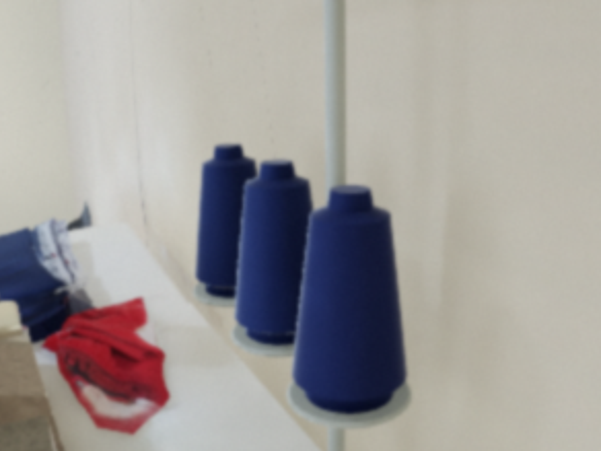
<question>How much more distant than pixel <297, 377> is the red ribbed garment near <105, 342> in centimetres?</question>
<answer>35.6</answer>
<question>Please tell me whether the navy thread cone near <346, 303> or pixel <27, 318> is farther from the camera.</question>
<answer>pixel <27, 318></answer>
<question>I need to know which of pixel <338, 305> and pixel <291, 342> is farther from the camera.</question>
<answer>pixel <291, 342></answer>
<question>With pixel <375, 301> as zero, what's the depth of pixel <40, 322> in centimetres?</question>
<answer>46.1</answer>
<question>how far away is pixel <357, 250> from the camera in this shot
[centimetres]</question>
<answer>35.5</answer>
